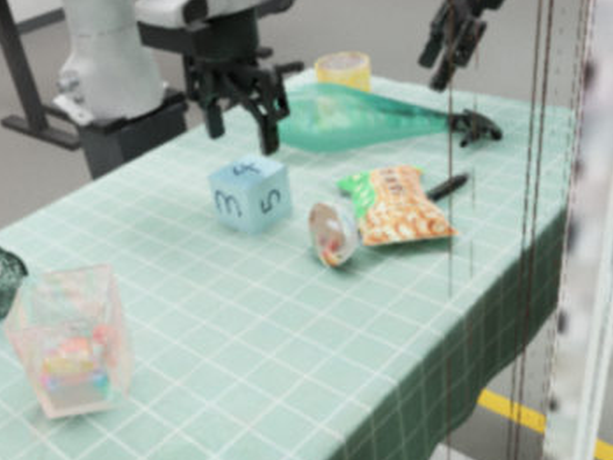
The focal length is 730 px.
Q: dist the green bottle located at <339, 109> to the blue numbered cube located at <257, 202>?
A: 205 mm.
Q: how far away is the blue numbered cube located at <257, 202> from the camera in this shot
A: 864 mm.
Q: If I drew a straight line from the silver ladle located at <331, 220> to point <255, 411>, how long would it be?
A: 264 mm.
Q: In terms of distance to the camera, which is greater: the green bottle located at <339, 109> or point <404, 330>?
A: The green bottle located at <339, 109>.
